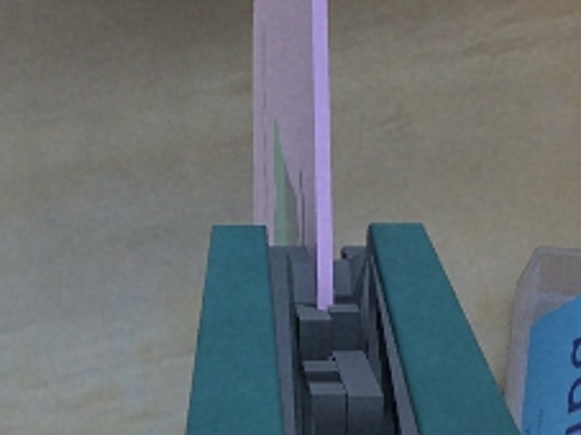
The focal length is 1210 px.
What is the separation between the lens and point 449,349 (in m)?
0.074

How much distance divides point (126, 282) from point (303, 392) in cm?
25.6

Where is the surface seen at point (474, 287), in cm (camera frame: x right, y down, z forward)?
(4.7, 1.8, 31.0)

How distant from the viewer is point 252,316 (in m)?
0.077

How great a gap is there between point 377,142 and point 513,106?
0.038 m

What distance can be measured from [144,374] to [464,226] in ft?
0.301

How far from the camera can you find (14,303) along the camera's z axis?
32.6 centimetres

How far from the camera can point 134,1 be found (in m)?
0.373

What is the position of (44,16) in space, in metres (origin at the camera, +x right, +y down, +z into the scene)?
(-0.077, -0.063, 0.375)

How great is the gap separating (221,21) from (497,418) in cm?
30.5

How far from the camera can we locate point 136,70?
0.359m

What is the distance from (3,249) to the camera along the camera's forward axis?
33.5 cm

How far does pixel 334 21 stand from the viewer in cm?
35.8

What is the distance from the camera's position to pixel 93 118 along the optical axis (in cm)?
35.3
